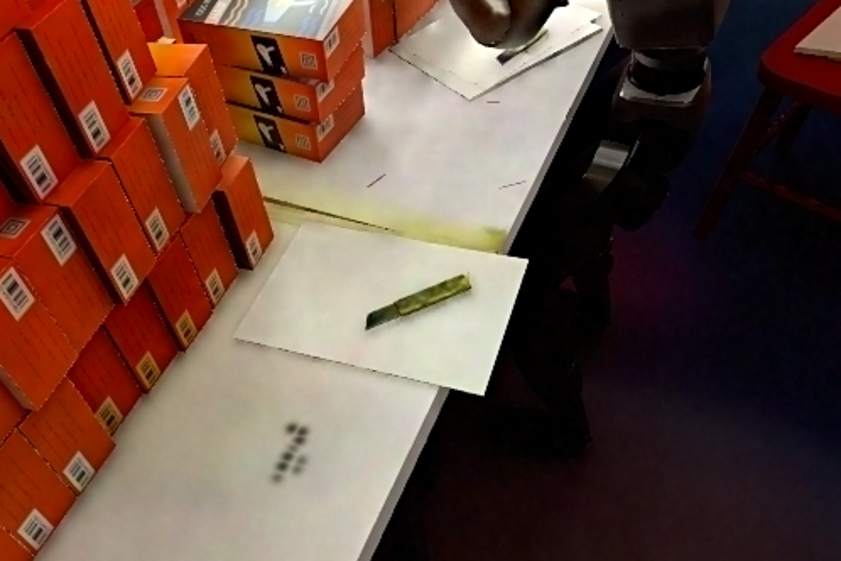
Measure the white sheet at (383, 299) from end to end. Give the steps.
Actual span ≈ 25.5 cm
Opposite edges: (271, 273), (506, 328)
Span in the image = √((506 - 271)² + (328 - 273)²) = 241 px
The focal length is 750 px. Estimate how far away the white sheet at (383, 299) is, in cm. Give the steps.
Depth = focal length × actual span / span in the image = 750 × 25.5 / 241 = 79.4 cm
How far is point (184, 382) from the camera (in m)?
0.721
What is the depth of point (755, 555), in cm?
129.8
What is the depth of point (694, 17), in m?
0.830
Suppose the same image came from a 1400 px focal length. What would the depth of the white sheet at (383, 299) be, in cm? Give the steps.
Depth = focal length × actual span / span in the image = 1400 × 25.5 / 241 = 148.1 cm
